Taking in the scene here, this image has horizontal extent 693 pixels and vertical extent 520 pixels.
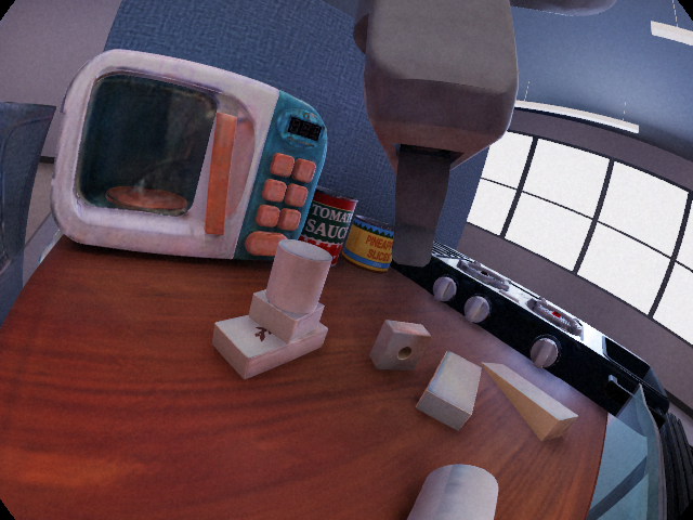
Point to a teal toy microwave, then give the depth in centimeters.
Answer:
[188, 155], 18.7 centimeters

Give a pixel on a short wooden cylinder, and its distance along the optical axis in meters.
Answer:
(301,267), 0.135 meters

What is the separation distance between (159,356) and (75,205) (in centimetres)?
13.7

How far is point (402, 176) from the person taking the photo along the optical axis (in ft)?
0.361

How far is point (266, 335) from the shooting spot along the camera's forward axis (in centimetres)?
14.3

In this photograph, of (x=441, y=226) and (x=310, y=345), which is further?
(x=441, y=226)

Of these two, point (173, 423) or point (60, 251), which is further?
point (60, 251)

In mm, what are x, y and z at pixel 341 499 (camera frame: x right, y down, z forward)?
(-2, 88, 81)

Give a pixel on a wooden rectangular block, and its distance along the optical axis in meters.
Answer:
(447, 406), 0.135 meters

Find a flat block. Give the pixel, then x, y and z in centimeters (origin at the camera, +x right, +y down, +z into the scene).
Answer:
[250,339], at (-4.7, 3.9, 13.5)

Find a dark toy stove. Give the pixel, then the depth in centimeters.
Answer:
[469, 282], 31.8 centimeters

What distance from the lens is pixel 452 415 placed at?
134mm

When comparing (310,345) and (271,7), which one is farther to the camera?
(271,7)

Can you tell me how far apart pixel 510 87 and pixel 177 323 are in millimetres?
177

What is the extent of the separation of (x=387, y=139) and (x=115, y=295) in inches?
6.82

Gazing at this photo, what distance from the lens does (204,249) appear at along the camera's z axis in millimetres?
215

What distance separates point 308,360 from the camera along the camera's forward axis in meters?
0.159

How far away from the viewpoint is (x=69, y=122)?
0.115 metres

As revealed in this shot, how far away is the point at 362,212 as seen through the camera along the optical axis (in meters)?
0.430

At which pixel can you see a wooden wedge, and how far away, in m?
(543, 414), 0.141 m

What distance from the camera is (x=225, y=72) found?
0.167m

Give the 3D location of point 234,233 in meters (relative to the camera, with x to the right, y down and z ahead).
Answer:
(-0.092, -0.022, 0.225)

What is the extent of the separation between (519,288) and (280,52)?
45.9cm
